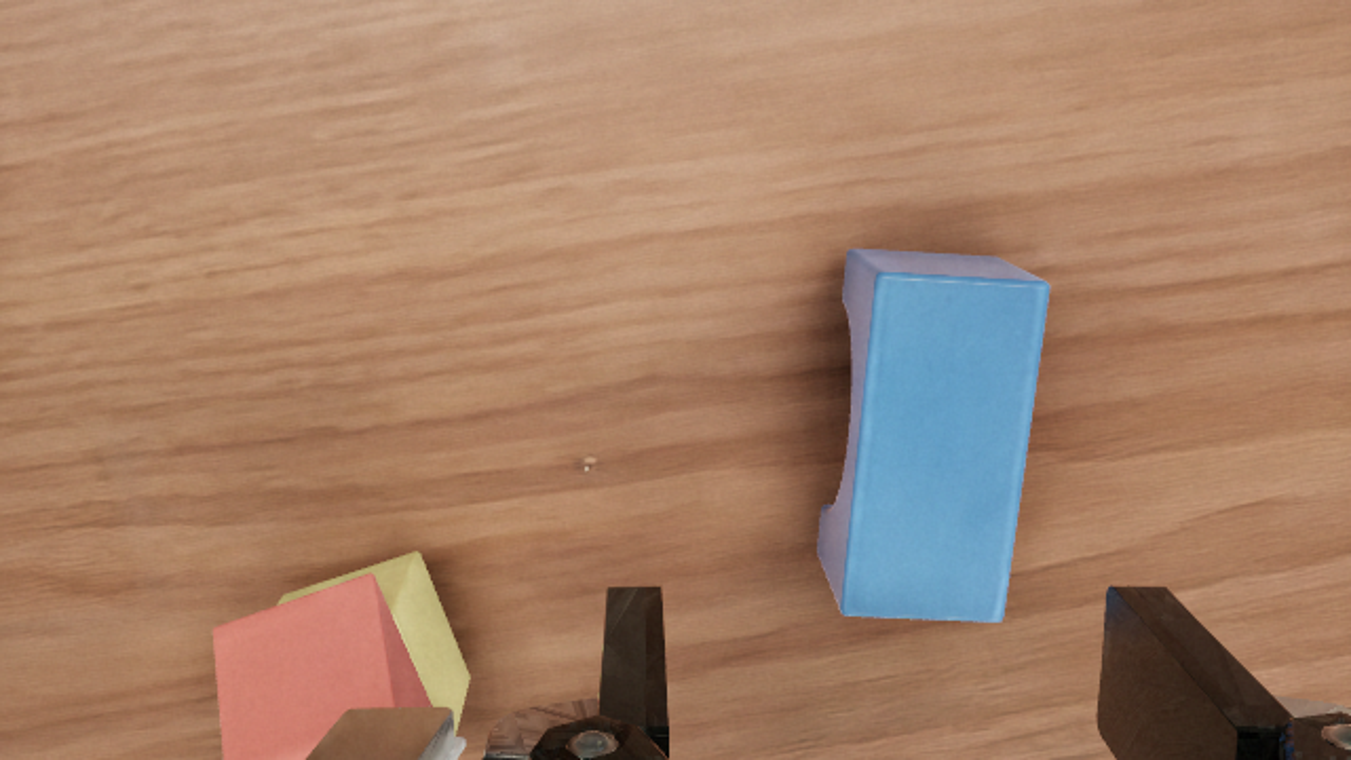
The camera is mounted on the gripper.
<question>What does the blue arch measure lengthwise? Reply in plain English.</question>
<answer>It's 2.5 inches long.</answer>
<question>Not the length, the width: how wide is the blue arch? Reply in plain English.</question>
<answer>I'd estimate 1.2 inches.</answer>
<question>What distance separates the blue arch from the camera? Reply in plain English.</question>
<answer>8.4 inches, roughly.</answer>
